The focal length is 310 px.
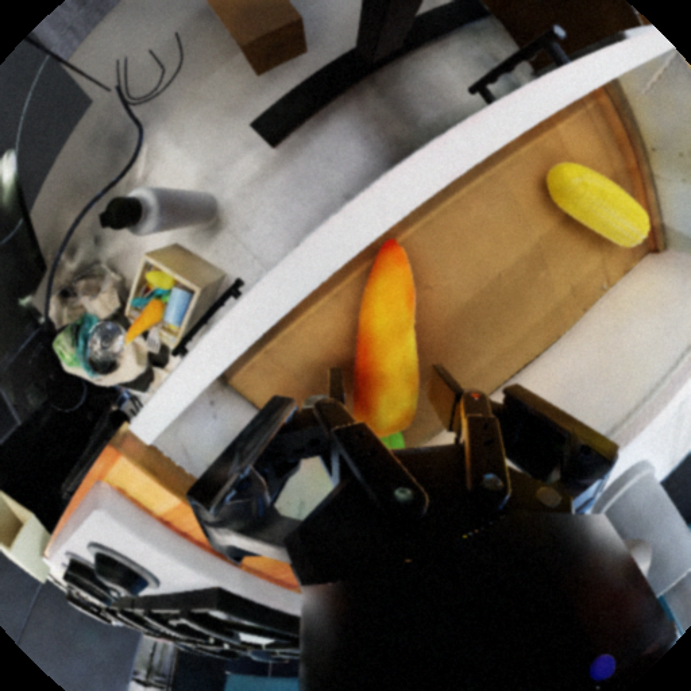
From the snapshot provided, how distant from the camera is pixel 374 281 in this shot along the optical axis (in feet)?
0.473

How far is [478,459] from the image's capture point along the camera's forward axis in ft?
0.260

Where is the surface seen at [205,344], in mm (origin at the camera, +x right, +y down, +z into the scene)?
(-42, 0, 85)

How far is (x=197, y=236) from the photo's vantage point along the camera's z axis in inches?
22.58

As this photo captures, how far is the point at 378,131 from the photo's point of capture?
0.503 metres

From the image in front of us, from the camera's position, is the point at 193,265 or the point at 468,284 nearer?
the point at 468,284

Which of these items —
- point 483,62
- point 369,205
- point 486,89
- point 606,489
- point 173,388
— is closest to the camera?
point 369,205

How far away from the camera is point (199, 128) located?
474 millimetres

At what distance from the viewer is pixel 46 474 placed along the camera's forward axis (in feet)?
1.359

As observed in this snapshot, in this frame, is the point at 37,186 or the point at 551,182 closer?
the point at 551,182

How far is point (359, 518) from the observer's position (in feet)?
0.225

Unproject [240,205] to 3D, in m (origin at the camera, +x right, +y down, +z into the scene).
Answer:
(-0.213, -0.284, 0.554)

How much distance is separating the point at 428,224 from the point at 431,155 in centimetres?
8.4

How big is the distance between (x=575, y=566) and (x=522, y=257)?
167mm

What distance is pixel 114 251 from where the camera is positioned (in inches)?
22.24

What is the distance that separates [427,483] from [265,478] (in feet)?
0.182

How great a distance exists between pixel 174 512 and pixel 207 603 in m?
0.059

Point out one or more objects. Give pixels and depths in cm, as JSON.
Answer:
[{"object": "yellow corn", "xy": [624, 213], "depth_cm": 11.3}, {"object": "stove knob", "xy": [108, 574], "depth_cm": 9.6}, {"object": "orange carrot", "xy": [375, 398], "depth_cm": 15.3}]
